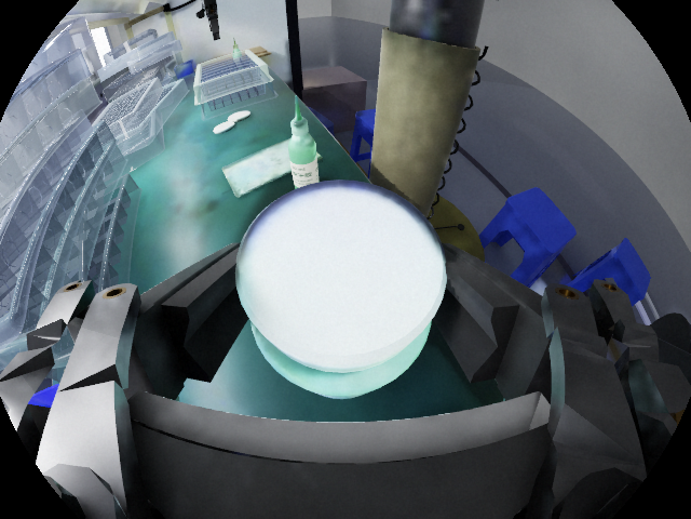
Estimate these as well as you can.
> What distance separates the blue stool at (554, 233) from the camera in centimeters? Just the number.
71.0
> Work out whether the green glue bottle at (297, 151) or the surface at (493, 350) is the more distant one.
green glue bottle at (297, 151)
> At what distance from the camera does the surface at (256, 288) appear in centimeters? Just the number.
6.9
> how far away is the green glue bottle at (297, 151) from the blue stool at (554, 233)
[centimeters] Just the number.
92.2
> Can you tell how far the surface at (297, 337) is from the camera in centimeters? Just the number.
6.2
